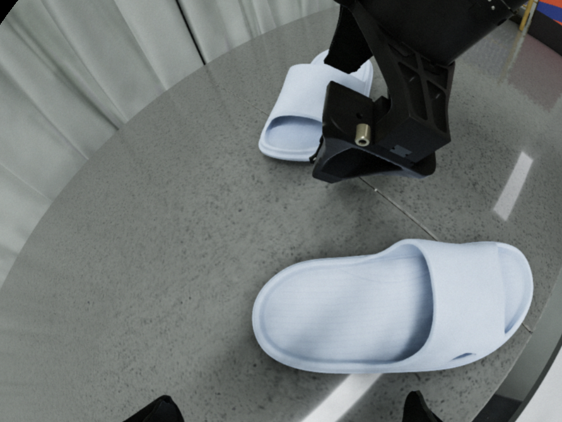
Looking down the gripper's axis, how far ahead of the tips is pixel (x=419, y=60)? Round it.
2 cm.
From the fingertips, how would one move along the gripper's axes to arrive at pixel (x=244, y=254)? Round it.
Left: 5 cm, up: 3 cm and forward: 15 cm.
Alignment to pixel (x=419, y=60), two components please: lateral and vertical. Round it.
Right: 5 cm and up: 14 cm.
How far is it, along the gripper's heading, from the fingertips to pixel (x=354, y=357)? Round it.
8 cm.
By how much, and which way, is pixel (x=354, y=357) off to the side of the gripper? Round it.
Right: 4 cm.
